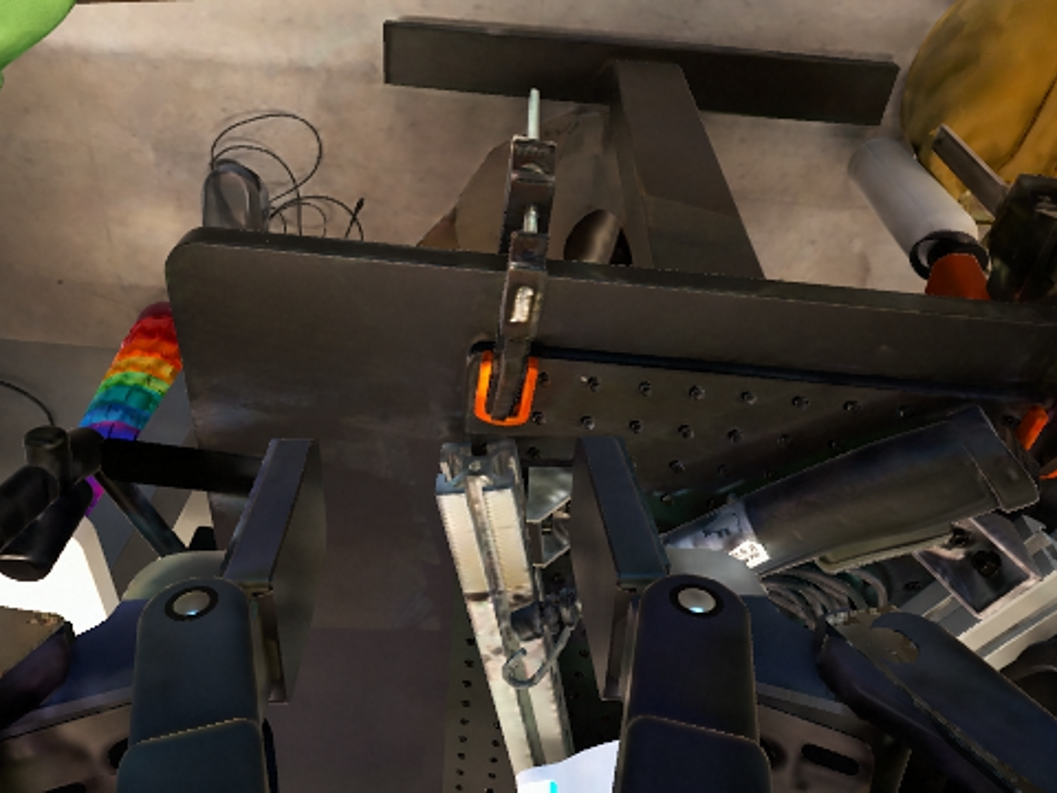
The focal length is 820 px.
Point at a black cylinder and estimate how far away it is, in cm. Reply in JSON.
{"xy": [853, 520], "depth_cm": 39.3}
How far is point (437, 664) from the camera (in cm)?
59.6
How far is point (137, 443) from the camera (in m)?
0.485
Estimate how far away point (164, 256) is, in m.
1.244
